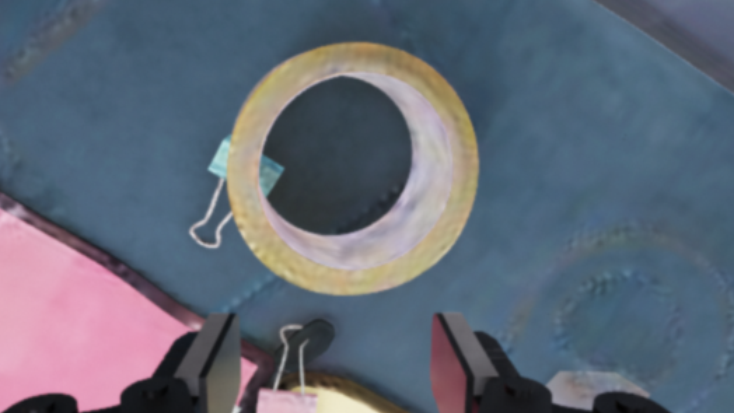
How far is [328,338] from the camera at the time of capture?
12.05 inches

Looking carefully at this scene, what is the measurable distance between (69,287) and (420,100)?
0.655ft

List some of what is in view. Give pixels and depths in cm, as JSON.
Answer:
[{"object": "teal binder clip", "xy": [220, 160], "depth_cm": 27.8}]

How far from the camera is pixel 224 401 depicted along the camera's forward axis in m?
0.132

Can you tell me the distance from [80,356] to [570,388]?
0.856 feet

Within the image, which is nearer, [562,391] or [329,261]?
[329,261]

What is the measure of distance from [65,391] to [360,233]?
179 millimetres

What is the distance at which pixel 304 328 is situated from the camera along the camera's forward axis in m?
0.304

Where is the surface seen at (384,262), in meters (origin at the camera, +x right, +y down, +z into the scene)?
(0.007, 0.023, 0.242)

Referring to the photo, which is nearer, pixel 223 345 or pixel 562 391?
pixel 223 345

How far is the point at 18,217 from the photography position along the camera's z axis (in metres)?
0.285

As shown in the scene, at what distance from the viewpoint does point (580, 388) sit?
322 millimetres

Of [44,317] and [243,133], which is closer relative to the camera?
[243,133]

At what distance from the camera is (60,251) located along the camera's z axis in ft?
0.949

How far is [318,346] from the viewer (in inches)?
12.08

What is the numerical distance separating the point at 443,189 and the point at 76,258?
0.609 ft

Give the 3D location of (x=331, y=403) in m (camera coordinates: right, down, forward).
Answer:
(-0.019, 0.106, 0.314)

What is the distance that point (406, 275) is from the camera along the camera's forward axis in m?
0.245
